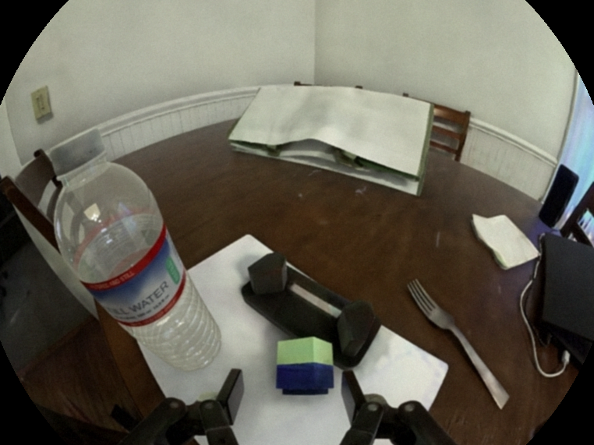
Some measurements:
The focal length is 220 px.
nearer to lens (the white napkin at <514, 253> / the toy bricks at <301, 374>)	toy bricks
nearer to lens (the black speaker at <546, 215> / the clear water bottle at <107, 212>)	clear water bottle
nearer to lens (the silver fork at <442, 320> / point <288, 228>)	silver fork at <442, 320>
